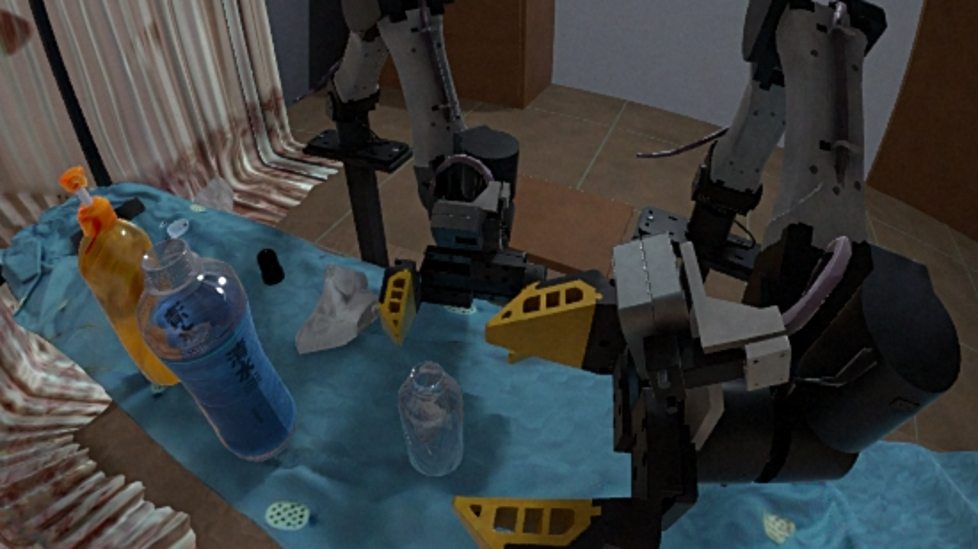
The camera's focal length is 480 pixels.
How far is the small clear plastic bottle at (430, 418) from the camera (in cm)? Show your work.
True span: about 4.8 cm
Opposite edges: (400, 418), (461, 418)
Span in pixels = 461 - 400 = 61 px
Distance from the camera = focal length * true span / span in pixels = 480 * 4.8 / 61 = 37.8 cm
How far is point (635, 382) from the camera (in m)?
0.223
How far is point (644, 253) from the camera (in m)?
0.159
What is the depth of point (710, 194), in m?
0.515
